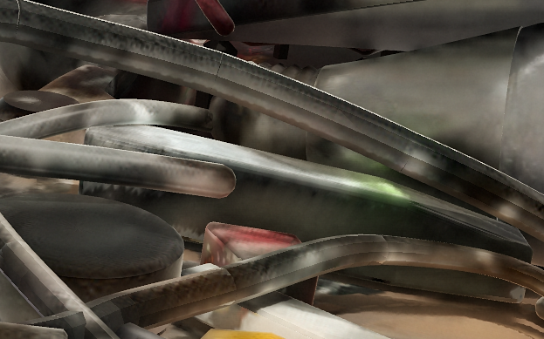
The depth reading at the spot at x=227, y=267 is 19 cm.
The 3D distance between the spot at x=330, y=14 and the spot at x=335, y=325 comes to 9 cm.
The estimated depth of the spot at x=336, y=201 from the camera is 23 cm.
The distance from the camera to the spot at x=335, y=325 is 20 cm.
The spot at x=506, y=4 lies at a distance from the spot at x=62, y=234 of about 11 cm.
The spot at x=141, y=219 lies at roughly 21 cm from the camera.
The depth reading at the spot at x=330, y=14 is 27 cm.
